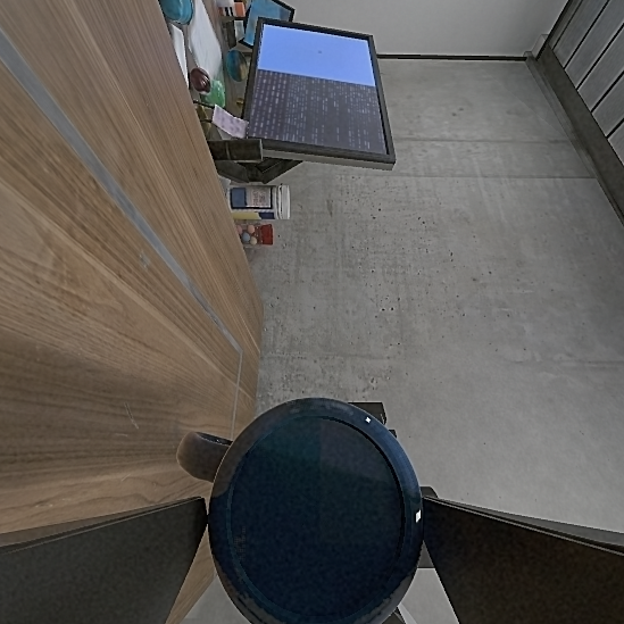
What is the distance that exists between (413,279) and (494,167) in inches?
33.33

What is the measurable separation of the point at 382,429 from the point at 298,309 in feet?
3.128

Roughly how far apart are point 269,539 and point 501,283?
4.255ft

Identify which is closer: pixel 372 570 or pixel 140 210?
pixel 372 570

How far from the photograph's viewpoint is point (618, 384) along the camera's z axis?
0.888m

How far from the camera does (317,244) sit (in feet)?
3.935

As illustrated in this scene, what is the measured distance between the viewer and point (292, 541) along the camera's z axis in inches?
2.78

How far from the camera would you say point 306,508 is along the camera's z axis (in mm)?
75

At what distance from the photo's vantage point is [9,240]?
0.178 m

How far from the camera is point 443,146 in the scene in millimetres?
1556

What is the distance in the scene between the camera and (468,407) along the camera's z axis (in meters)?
0.851

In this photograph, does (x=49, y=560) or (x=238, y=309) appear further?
(x=238, y=309)

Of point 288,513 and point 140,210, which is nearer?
point 288,513

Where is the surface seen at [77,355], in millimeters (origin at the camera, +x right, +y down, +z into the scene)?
(-191, 41, 216)

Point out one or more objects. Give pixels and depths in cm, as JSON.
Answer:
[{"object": "dark blue cup", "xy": [308, 515], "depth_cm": 7.4}]

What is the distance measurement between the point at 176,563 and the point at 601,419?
127.8 cm

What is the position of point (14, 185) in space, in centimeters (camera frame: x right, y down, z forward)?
(-18.9, -7.5, 18.5)

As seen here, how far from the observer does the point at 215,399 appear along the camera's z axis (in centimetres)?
50.5
